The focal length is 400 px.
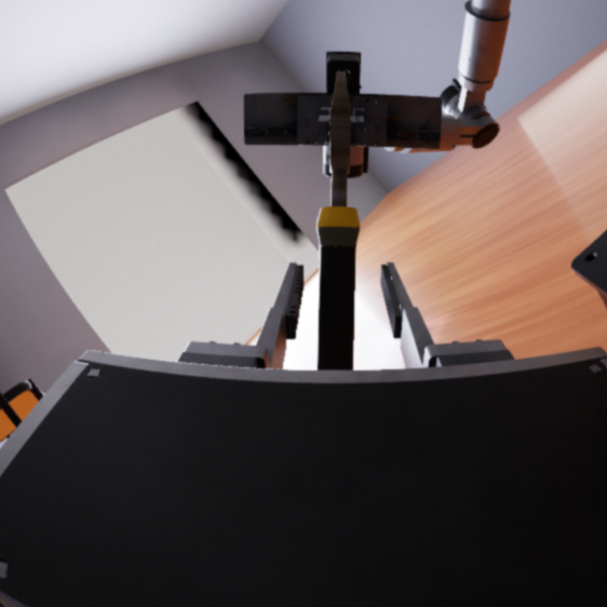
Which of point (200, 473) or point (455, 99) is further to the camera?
point (455, 99)

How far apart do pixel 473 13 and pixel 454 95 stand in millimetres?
197

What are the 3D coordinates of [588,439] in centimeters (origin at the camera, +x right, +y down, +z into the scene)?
(6.2, 3.5, 7.1)

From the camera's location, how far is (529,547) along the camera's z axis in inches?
2.10

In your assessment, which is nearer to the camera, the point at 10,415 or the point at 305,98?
the point at 305,98

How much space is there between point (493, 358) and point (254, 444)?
71mm

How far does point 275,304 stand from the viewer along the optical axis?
0.170 m

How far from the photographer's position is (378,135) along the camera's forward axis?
273 mm

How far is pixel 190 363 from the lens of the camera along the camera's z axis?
108mm

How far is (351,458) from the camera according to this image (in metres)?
0.079

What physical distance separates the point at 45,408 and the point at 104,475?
0.030m

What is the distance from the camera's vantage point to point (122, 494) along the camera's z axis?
0.225 ft

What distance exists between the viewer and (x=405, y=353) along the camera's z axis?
0.152 meters

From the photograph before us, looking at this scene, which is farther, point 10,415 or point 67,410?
point 10,415

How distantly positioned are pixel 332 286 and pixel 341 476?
130mm

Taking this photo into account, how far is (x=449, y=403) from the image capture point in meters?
0.090

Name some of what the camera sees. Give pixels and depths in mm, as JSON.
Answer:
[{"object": "black handled pliers", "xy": [336, 347], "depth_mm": 198}, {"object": "orange shelved trolley", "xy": [9, 406], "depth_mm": 605}]

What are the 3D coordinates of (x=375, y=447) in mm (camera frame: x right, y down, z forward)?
(15, 31, 81)
